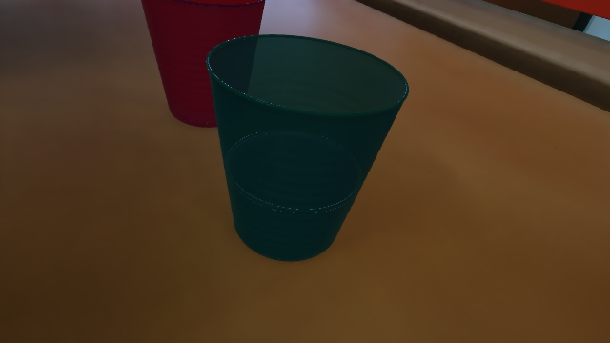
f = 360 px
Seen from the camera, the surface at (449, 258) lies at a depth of 18 centimeters.
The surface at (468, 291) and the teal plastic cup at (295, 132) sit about 12 centimeters from each other.
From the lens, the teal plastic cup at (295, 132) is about 11 centimeters away.
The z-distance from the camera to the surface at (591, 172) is 27 centimeters.
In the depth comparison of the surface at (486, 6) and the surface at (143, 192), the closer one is the surface at (143, 192).
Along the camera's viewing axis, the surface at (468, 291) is 16 centimeters out.
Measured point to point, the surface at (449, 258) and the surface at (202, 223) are 12 centimeters apart.
